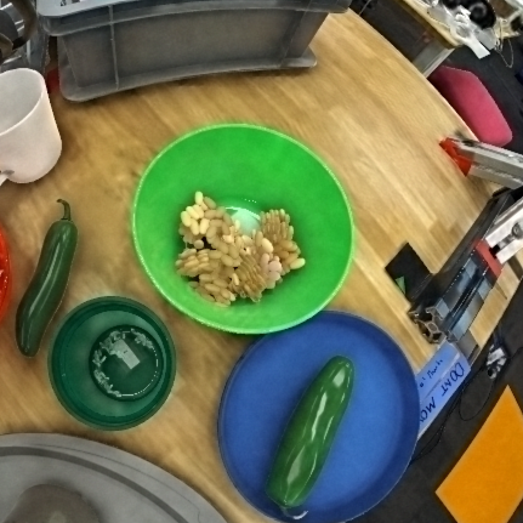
**Question:** Determine the physical width of the pepper at <302, 450>.
a: 1.5 inches
b: 2.2 inches
**Answer:** a

**Question:** If I'm looking through this camera, how far away is the white cup at <32, 141>?
a: 22.3 inches
b: 8.0 inches
c: 13.4 inches
**Answer:** b

**Question:** What's the distance from my viewpoint to the dark green cup at <109, 345>?
a: 6.7 inches
b: 9.8 inches
**Answer:** b

